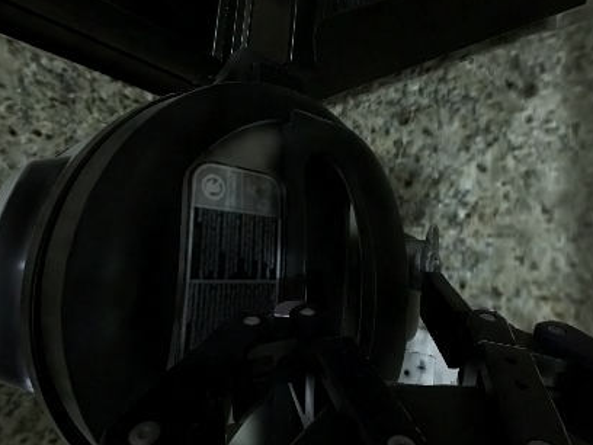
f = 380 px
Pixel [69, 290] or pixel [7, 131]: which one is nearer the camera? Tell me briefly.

Closer: pixel [69, 290]

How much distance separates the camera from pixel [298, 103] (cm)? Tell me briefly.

20.6 cm.

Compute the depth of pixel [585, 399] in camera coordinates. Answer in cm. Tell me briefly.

Looks like 11.1 cm.

